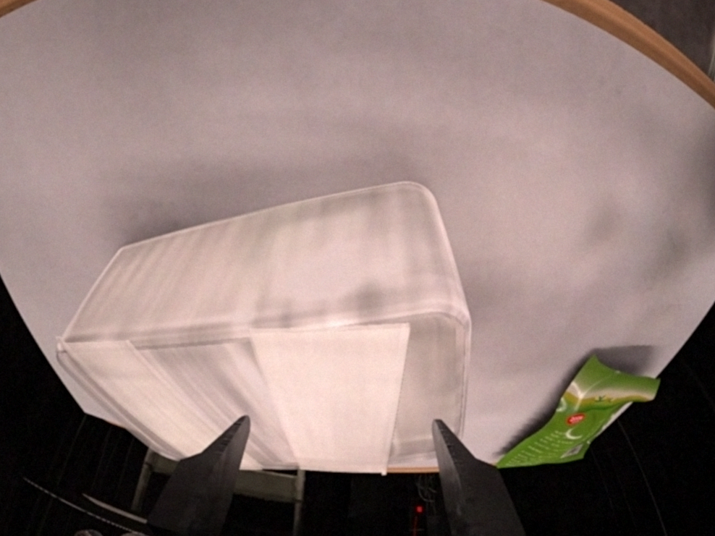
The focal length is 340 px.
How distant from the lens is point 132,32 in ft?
0.399

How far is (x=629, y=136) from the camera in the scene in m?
0.152

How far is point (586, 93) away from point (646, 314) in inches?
9.03

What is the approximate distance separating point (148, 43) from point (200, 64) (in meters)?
0.036

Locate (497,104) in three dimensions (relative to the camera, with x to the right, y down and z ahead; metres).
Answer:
(0.072, -0.084, 0.150)

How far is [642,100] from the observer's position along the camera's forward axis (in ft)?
0.450

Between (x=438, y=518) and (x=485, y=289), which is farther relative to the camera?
(x=438, y=518)

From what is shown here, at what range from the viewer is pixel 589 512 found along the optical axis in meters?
1.028

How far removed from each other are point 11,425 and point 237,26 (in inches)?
66.47

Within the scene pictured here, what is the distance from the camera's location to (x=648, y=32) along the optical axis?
0.405 ft

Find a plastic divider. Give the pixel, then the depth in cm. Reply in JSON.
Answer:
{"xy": [345, 393], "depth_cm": 12.9}

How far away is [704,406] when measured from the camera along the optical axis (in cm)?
69.0

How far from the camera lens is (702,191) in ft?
0.544

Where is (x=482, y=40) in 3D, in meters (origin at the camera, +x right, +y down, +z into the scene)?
(0.060, -0.110, 0.131)

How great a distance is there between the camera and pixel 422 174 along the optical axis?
6.88 inches

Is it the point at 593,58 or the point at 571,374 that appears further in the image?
the point at 571,374

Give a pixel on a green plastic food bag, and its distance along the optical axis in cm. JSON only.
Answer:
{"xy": [609, 387], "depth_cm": 26.8}

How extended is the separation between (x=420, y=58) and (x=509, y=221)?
10.8 centimetres

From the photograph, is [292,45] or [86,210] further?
[86,210]
